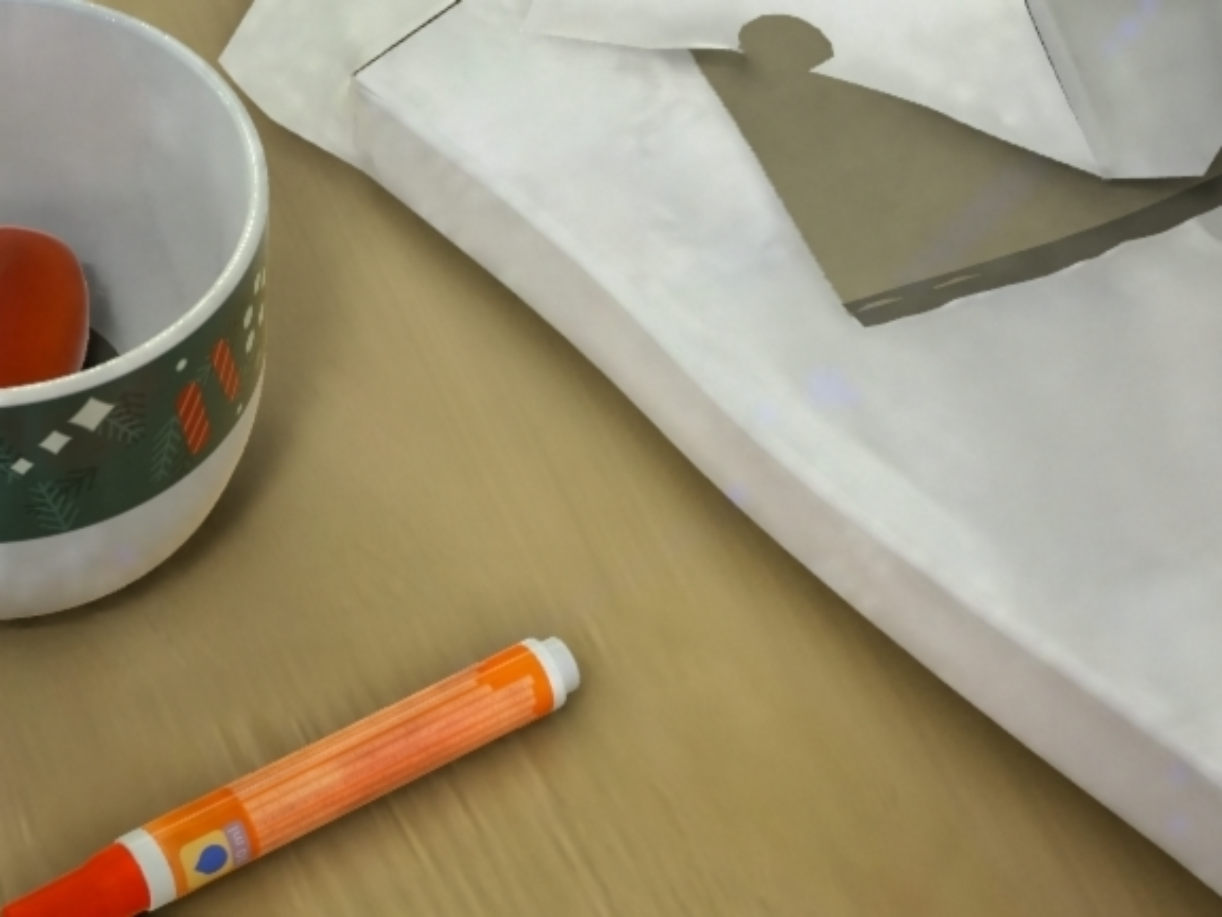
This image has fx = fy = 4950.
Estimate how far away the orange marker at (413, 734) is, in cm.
107.0
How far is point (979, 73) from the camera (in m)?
1.09
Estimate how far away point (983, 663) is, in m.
1.01
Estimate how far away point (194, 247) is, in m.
1.07
